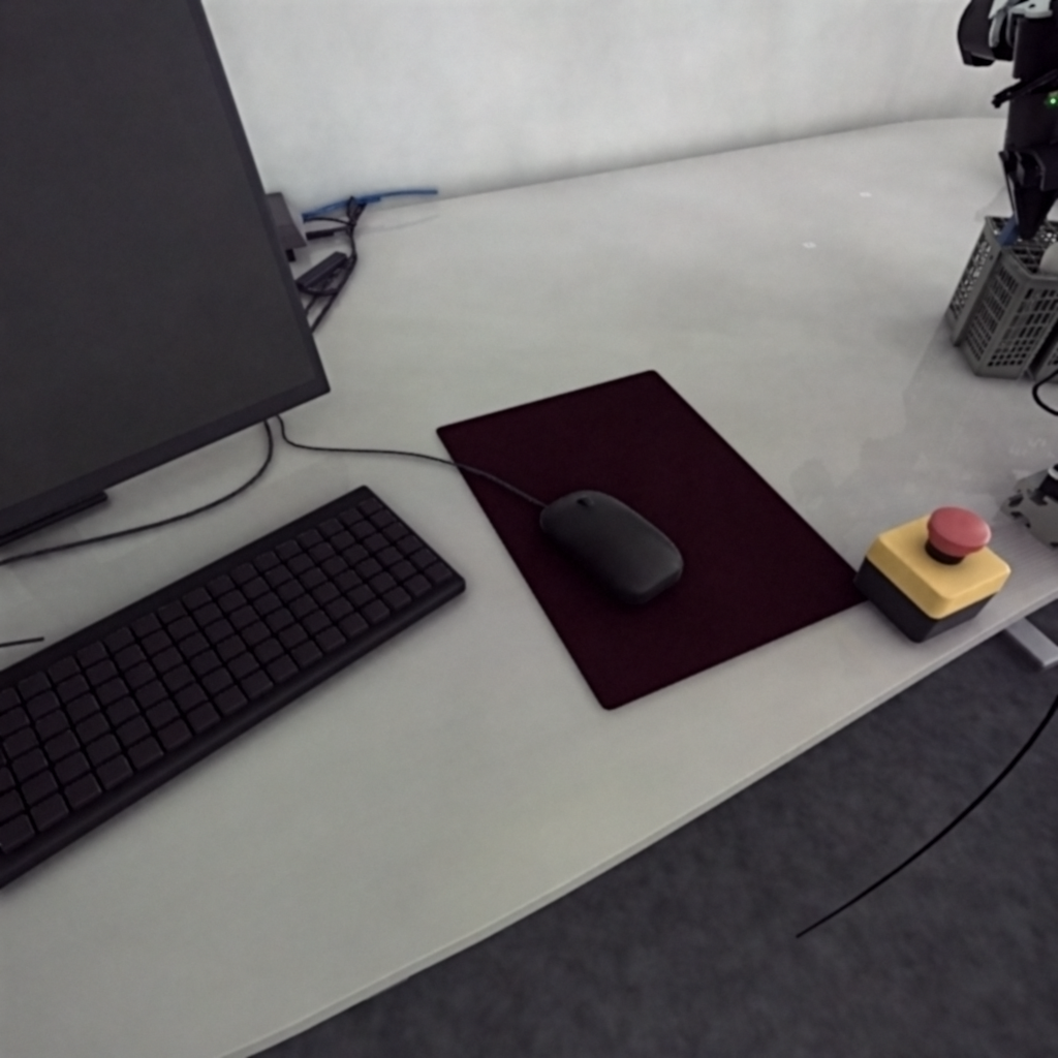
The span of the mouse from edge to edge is 0.06 m.
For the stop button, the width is 0.09 m.
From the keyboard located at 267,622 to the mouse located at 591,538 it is 0.25 m.
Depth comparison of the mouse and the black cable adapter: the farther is the black cable adapter.
